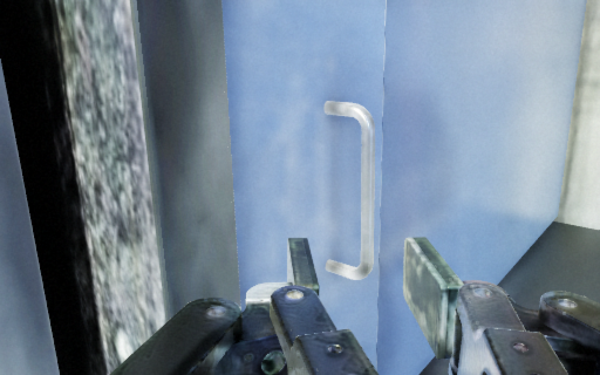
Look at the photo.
1. What is the distance between the camera and the spot at 438,334? Report lengths in inches.
5.4
2. Which has the larger depth value, the spot at 447,189 or the spot at 155,268?
spot at 447,189
3. Depth estimate for the spot at 443,135, please. Report lengths in inches.
17.2
4. What's the depth of the spot at 284,176 in this frame? Report lengths in inches.
10.8
5. Check which of the spot at 15,260 and the spot at 425,252 is farther from the camera.
spot at 15,260
6. distance the spot at 15,260 and the spot at 284,176
Report lengths in inches.
5.3
